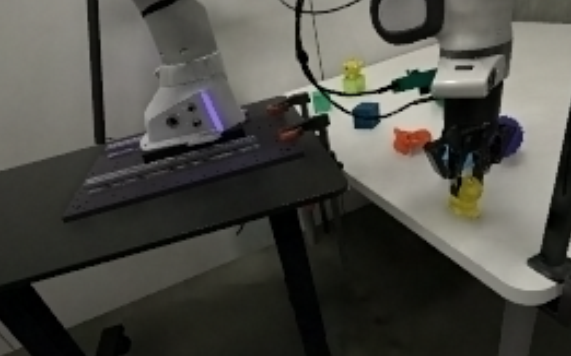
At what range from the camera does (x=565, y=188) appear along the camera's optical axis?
1.484 ft

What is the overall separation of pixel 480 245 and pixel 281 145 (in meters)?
0.401

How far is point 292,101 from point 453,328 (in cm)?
85.8

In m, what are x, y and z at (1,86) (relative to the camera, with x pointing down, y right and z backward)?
(-0.263, -0.844, -1.228)

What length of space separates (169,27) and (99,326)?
129.9 cm

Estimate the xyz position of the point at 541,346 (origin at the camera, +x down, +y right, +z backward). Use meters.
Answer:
(0.484, 0.733, -1.063)

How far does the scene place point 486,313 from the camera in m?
1.201

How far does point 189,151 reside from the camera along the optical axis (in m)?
0.787

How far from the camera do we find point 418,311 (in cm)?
126.5

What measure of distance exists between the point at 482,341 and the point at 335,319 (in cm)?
45.6

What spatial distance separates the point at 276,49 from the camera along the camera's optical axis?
1.494m

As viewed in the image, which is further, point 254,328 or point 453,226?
point 254,328

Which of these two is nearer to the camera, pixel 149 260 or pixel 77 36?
pixel 77 36

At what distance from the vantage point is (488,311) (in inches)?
47.52

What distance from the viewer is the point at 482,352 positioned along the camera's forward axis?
108.3 centimetres

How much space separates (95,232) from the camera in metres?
0.661
